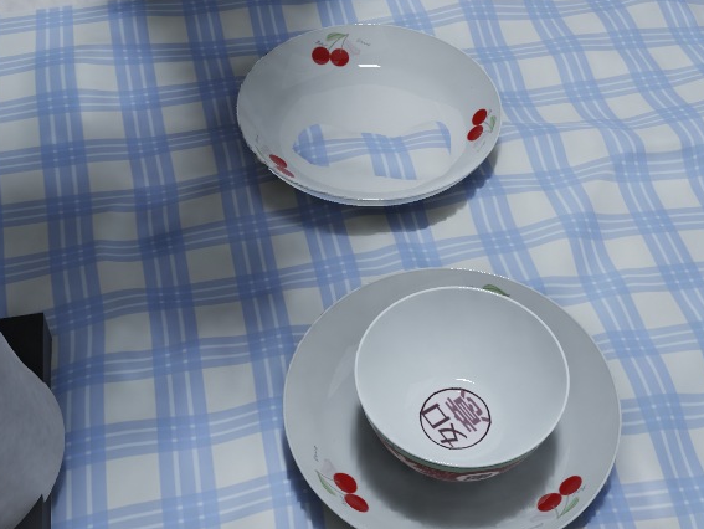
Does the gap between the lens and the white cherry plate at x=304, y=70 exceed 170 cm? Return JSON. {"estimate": false}
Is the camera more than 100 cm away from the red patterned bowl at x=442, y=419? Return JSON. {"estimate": false}
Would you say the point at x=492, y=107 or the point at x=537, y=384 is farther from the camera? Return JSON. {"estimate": "point at x=492, y=107"}
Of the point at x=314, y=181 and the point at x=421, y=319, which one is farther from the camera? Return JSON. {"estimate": "point at x=314, y=181"}
